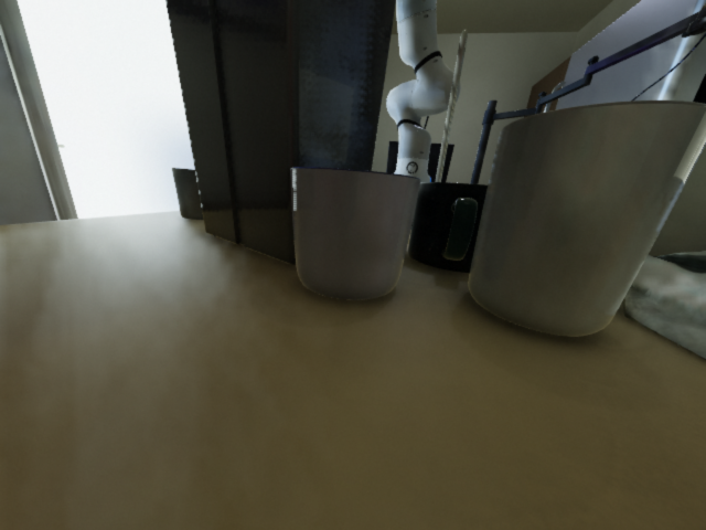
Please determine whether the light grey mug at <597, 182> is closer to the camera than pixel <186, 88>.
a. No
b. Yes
b
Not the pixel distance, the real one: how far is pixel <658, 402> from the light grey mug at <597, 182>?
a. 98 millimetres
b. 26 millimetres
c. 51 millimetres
a
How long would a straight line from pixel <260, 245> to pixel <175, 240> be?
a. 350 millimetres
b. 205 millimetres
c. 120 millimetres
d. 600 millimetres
c
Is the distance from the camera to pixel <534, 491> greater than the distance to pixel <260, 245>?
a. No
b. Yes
a
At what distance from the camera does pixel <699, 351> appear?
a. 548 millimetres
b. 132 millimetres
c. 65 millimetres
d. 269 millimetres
b
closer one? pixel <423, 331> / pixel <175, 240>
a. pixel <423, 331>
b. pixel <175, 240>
a
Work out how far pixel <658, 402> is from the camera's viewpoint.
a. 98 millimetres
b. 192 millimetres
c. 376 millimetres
a
